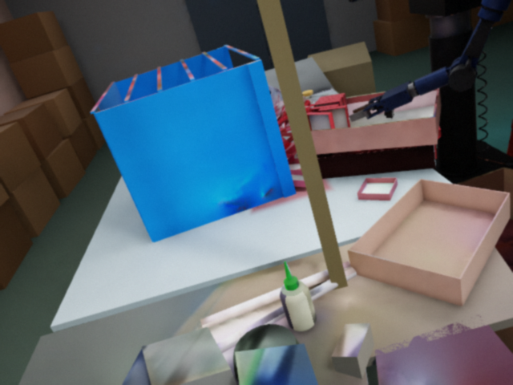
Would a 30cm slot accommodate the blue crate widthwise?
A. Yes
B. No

B. No

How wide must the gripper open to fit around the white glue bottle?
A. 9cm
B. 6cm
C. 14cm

B. 6cm

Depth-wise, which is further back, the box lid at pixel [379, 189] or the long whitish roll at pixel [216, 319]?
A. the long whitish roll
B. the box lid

B. the box lid

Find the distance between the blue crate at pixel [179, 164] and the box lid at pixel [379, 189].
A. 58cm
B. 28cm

A. 58cm

